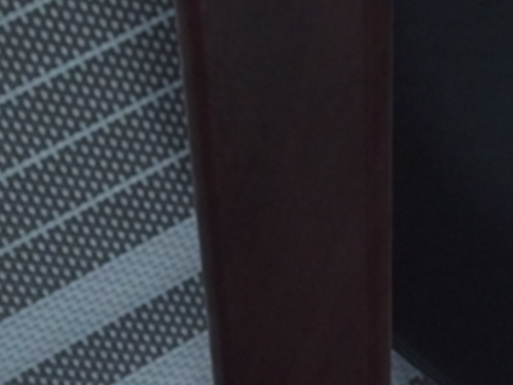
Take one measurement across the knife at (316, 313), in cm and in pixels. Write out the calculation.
Actual span ≈ 1.4 cm
Opposite edges: (206, 313), (391, 313)
Apparent span = 391 - 206 = 185 px
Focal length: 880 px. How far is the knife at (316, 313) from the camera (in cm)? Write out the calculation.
Depth = focal length · actual span / apparent span = 880 · 1.4 / 185 = 6.7 cm
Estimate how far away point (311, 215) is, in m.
0.065
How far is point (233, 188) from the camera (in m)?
0.064
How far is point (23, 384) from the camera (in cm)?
17.8
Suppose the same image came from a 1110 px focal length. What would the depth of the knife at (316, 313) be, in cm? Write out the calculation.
Depth = focal length · actual span / apparent span = 1110 · 1.4 / 185 = 8.4 cm
